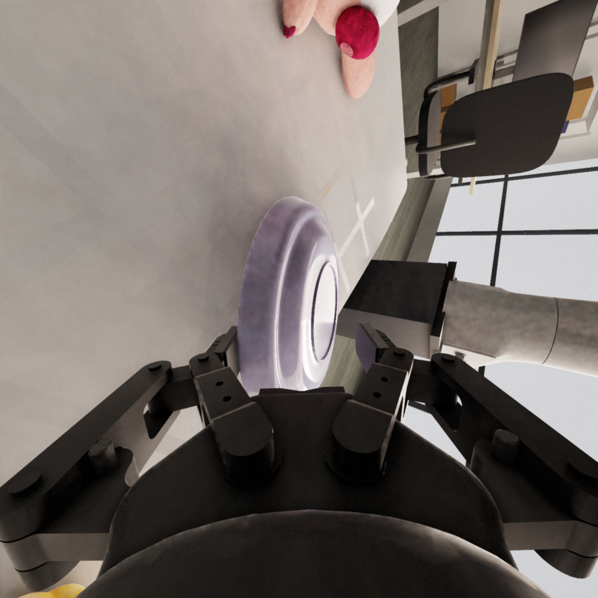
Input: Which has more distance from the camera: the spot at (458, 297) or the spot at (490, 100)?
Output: the spot at (490, 100)
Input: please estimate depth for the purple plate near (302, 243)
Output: approximately 0.15 m
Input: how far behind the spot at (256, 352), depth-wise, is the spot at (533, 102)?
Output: approximately 1.05 m
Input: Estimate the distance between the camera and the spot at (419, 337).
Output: approximately 0.43 m
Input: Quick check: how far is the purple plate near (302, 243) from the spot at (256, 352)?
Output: approximately 0.08 m
